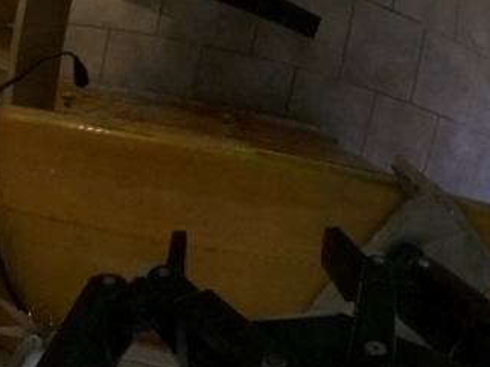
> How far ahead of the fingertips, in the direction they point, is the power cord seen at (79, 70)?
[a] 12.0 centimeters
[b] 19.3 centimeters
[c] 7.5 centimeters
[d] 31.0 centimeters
[d] 31.0 centimeters
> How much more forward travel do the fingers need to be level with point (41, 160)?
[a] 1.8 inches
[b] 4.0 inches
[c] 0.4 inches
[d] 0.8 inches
[b] 4.0 inches
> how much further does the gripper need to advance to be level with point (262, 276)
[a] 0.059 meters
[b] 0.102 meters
[b] 0.102 meters
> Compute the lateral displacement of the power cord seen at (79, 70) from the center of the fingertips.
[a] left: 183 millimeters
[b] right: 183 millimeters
[a] left: 183 millimeters
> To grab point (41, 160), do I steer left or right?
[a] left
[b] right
[a] left
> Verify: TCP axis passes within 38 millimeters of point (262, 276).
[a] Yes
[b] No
[b] No
